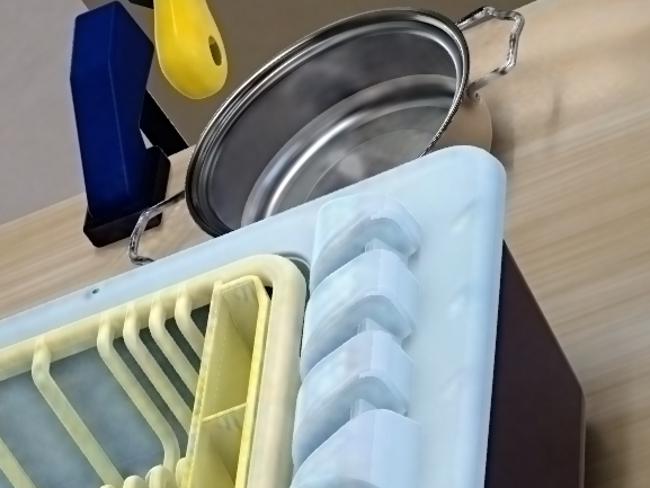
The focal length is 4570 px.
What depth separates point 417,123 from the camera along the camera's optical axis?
57.08 inches

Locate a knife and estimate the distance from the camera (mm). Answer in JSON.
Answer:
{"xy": [183, 27], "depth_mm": 1348}

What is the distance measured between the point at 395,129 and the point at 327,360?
0.260m

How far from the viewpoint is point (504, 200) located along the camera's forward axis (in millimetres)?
1259

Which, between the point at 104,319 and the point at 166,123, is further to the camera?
the point at 166,123

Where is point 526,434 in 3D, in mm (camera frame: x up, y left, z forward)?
(-51, -54, 1230)

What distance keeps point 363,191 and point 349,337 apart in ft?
0.251

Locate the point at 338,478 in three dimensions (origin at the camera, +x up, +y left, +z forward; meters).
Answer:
(-0.060, -0.003, 1.167)

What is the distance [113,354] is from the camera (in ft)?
4.237

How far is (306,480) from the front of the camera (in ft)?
3.849

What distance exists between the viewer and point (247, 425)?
1.225 metres

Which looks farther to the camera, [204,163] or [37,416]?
[204,163]

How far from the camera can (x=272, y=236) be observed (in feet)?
4.242

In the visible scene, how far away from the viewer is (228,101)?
4.778 ft

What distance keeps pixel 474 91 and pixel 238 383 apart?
6.63 inches

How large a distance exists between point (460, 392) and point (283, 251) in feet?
0.349

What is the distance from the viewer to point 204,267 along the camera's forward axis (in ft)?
4.263

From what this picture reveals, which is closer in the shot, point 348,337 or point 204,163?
point 348,337
